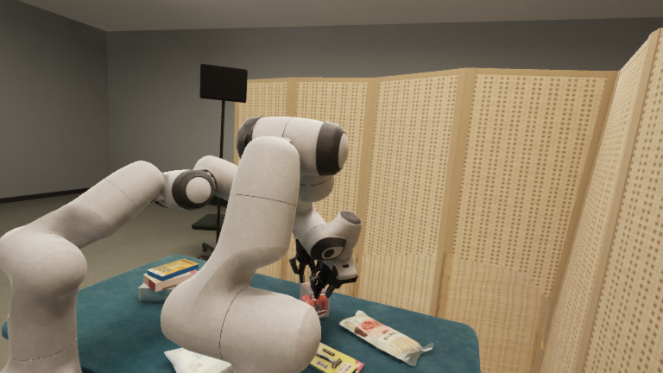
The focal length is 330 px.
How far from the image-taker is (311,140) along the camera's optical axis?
22.85 inches

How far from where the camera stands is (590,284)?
1032 millimetres

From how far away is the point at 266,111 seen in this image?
2117 mm

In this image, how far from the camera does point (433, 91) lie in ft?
4.995

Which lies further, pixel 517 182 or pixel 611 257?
pixel 517 182

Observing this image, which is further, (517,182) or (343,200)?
(343,200)

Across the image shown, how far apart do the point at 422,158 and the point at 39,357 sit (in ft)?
4.792

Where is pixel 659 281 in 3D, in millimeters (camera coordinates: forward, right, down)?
(712, 713, 207)

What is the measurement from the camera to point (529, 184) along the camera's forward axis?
1395 millimetres

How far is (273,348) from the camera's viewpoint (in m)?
0.444

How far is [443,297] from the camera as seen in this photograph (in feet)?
5.053

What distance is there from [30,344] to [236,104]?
1.834 m

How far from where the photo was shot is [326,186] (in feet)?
2.504

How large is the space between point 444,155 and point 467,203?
23.7cm

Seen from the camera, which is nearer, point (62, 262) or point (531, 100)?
point (62, 262)

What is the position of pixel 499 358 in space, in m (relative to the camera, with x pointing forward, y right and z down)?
(1.544, 0.790, 0.811)

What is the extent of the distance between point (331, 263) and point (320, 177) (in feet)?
1.194
